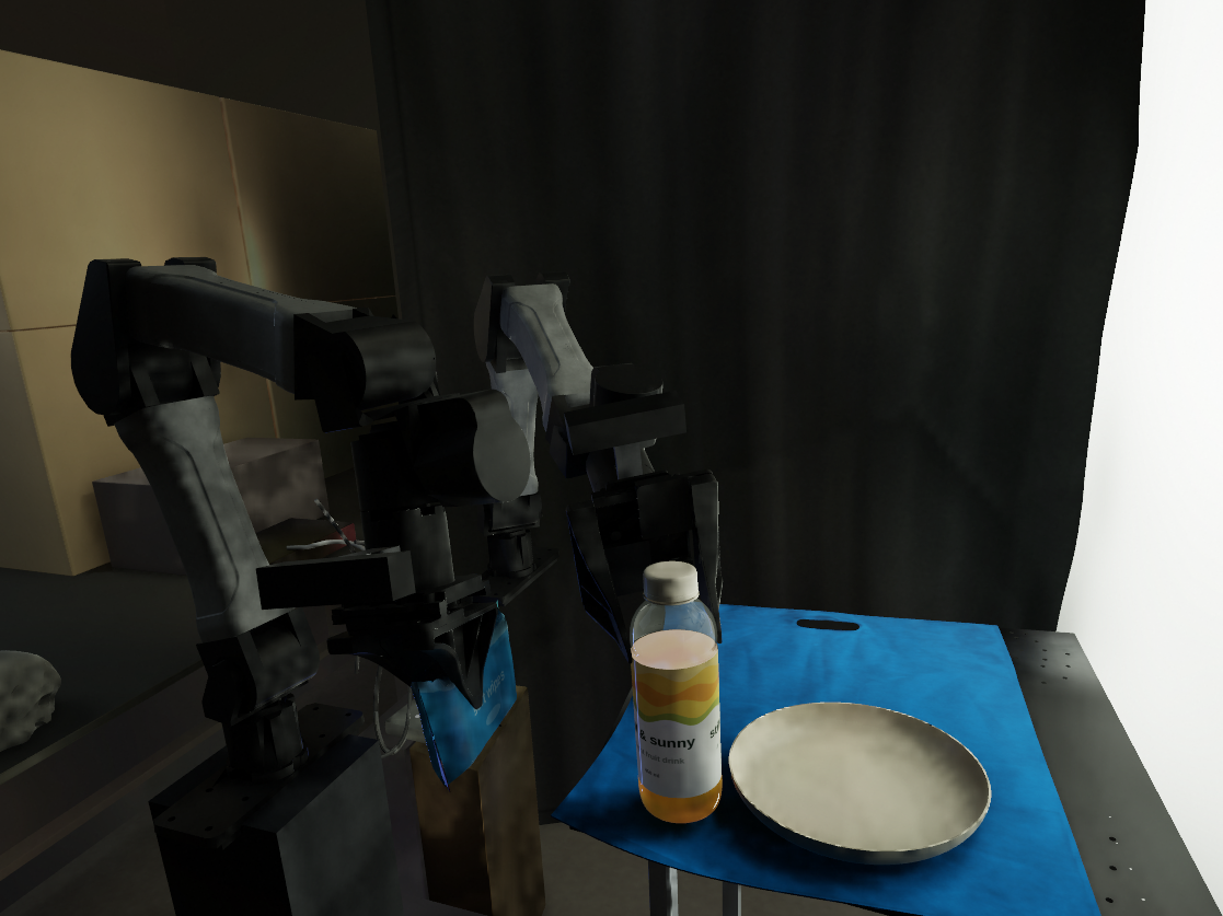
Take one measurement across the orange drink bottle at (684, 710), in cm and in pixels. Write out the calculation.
Physical size ≈ 6.4 cm
Edges: (634, 713), (719, 709)
Size in pixels = √((719 - 634)² + (713 - 709)²) = 85 px
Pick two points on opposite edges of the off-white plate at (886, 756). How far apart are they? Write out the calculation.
Physical size ≈ 19.7 cm
Edges: (729, 762), (989, 805)
Size in pixels = √((989 - 729)² + (805 - 762)²) = 264 px
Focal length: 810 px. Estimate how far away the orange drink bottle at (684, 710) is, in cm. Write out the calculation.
Distance = focal length × physical size / size in pixels = 810 × 6.4 / 85 = 61.0 cm
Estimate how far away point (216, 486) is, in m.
0.669
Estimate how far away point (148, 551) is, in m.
1.407
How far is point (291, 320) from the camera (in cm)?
52.7
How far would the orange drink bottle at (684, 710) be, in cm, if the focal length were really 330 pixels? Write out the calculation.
Distance = focal length × physical size / size in pixels = 330 × 6.4 / 85 = 24.8 cm
